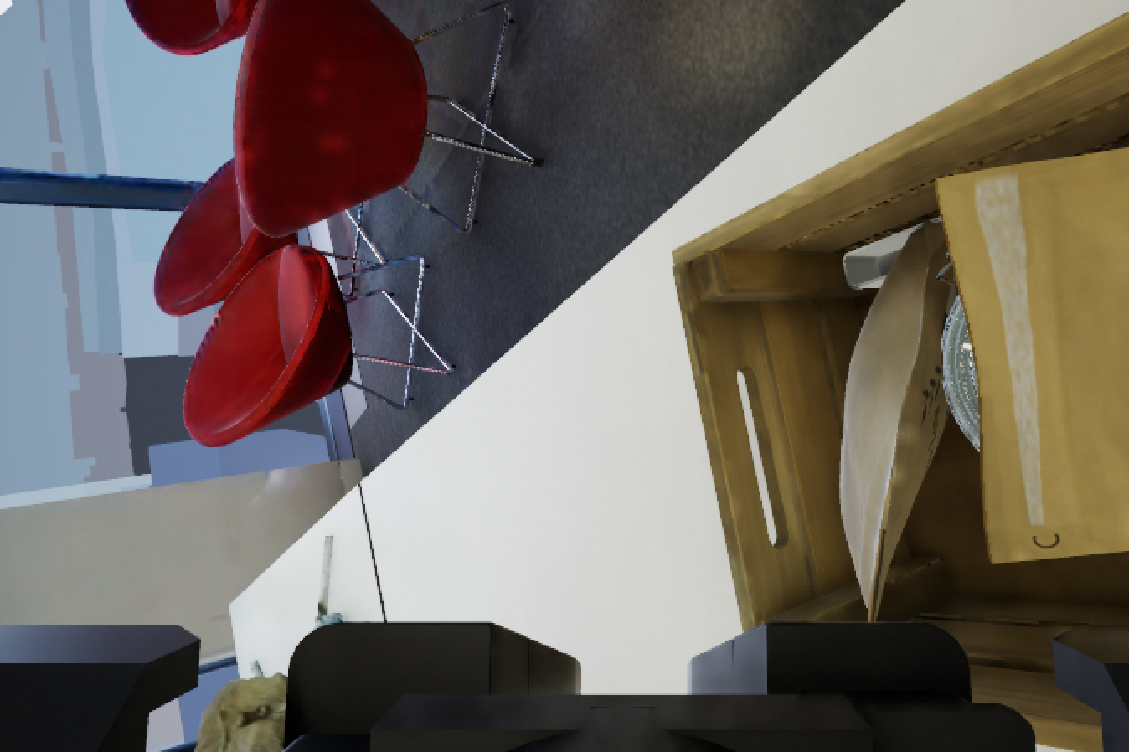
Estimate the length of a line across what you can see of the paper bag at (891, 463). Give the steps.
Physical size ≈ 18.0 cm
Endpoints: (880, 602), (911, 232)
Size in pixels = √((911 - 880)² + (602 - 232)²) = 371 px
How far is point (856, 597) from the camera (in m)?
0.36
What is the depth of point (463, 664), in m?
0.10
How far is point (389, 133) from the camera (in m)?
1.90
